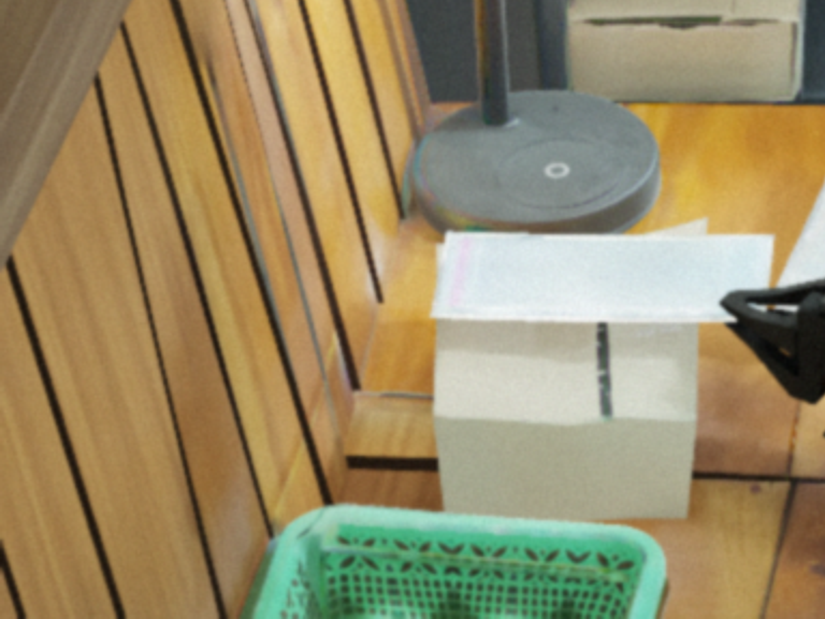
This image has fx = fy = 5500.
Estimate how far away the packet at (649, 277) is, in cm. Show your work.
Physical size ≈ 20.5 cm
Edges: (438, 276), (768, 279)
Size in pixels = √((768 − 438)² + (279 − 276)²) = 330 px
Depth = focal length × physical size / size in pixels = 5500 × 20.5 / 330 = 341.7 cm
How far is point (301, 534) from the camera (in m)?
3.26
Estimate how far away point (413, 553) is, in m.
3.26
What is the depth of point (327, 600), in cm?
327.6
